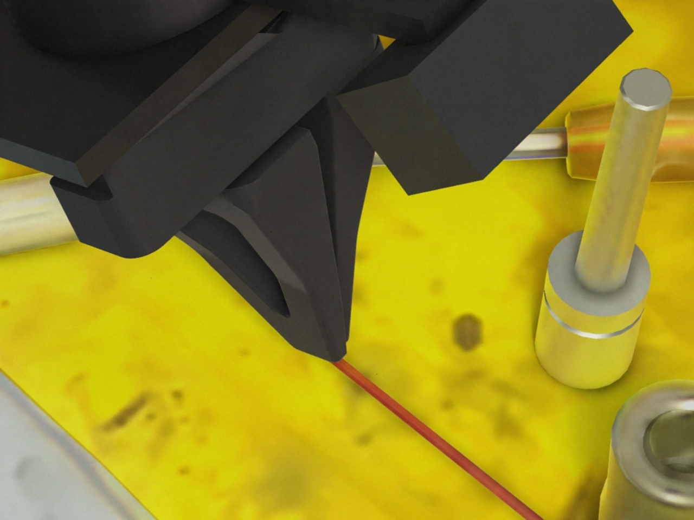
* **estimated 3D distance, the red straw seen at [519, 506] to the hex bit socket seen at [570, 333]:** 4.9 cm.
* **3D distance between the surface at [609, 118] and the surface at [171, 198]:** 16.6 cm.
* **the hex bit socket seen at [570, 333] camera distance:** 59.9 cm.
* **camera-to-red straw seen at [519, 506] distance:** 56.8 cm.
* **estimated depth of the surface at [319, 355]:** 58.4 cm.
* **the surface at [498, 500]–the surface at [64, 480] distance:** 9.5 cm.
